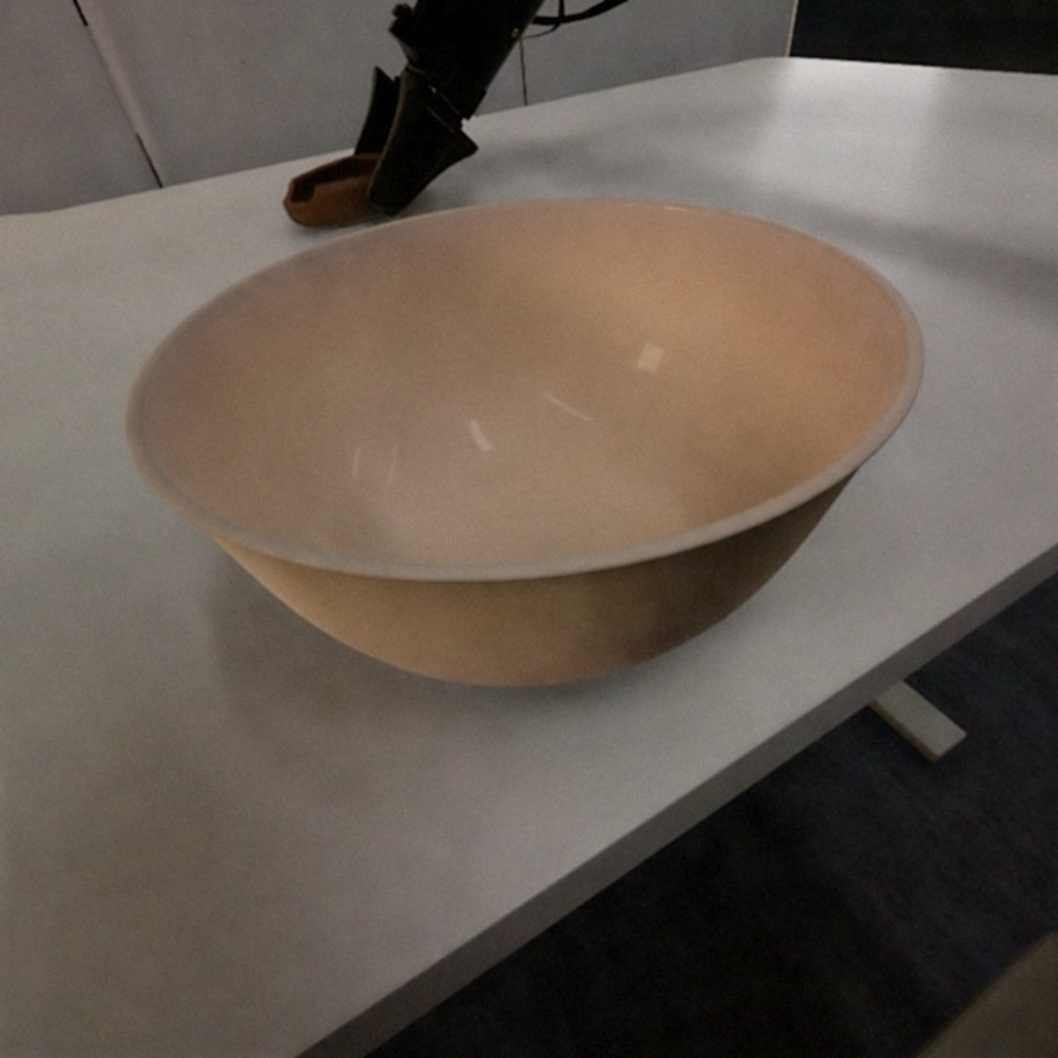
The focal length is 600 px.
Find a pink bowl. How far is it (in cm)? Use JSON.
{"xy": [416, 509], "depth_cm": 17.7}
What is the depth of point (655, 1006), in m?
0.681
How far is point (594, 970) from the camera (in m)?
0.710
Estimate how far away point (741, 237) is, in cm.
15.0
